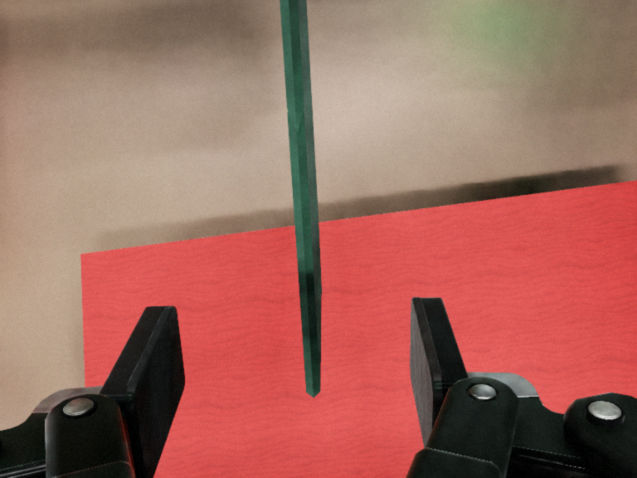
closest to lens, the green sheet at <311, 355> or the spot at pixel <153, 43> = green sheet at <311, 355>
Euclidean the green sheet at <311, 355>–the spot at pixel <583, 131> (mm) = 586
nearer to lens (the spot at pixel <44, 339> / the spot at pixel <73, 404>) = spot at pixel <73, 404>
